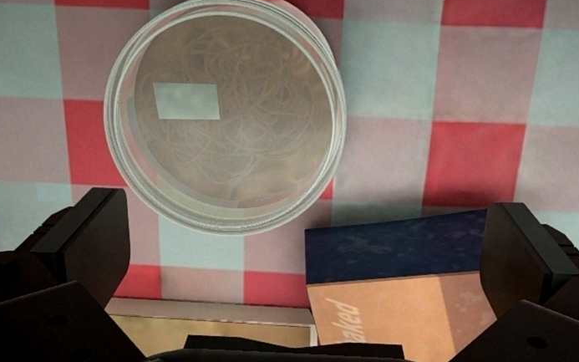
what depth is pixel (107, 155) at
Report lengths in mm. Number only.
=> 286
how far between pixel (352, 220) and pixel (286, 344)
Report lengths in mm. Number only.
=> 70
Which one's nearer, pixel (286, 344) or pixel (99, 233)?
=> pixel (99, 233)
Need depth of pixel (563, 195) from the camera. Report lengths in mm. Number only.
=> 282
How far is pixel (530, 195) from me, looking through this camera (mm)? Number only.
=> 281
